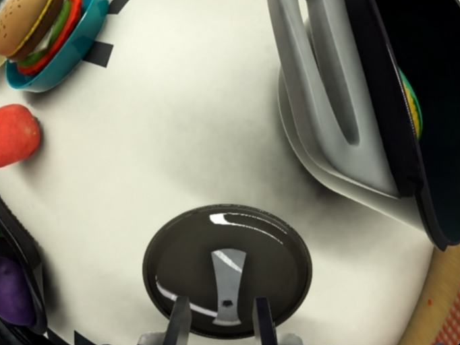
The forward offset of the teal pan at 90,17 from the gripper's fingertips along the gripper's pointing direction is 1.5cm.
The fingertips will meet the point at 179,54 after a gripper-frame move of 2.7cm left, 14.9cm up and 3.2cm forward.
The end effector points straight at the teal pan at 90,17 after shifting 9.0cm left and 18.3cm up.
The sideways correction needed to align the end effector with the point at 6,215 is 21.9cm left.
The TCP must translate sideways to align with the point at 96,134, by 8.3cm left.
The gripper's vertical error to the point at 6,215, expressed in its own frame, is 3.1cm up.
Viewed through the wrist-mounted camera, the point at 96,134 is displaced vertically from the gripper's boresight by 10.0cm up.
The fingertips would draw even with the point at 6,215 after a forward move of 1.4cm.
